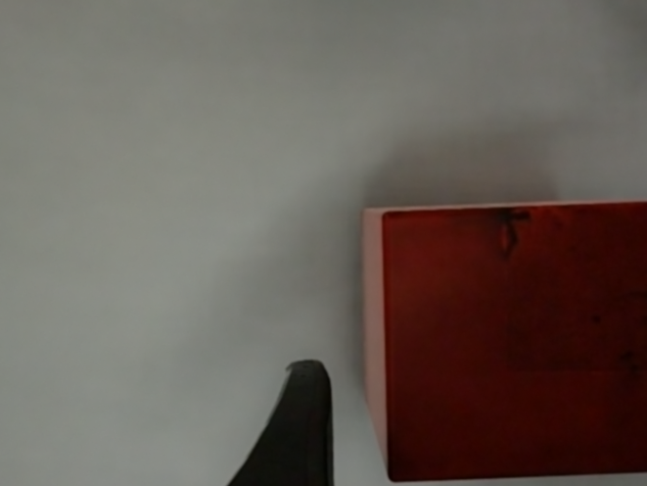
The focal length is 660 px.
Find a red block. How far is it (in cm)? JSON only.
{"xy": [463, 396], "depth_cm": 11.6}
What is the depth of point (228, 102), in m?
0.157
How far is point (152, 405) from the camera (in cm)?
16.7
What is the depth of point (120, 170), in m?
0.159
